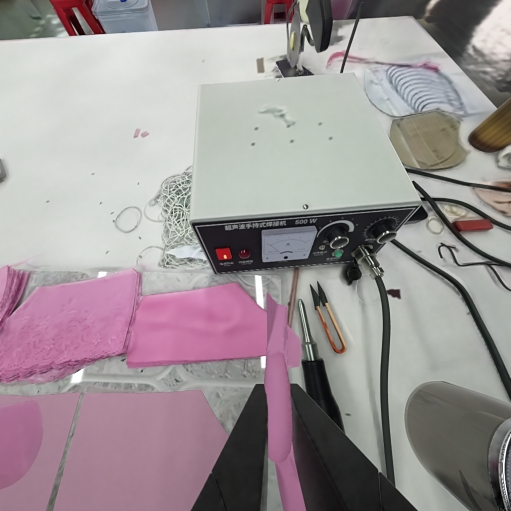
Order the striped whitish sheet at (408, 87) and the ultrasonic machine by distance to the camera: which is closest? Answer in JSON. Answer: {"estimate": "ultrasonic machine"}
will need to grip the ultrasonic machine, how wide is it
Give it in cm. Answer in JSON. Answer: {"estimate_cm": 26.1}
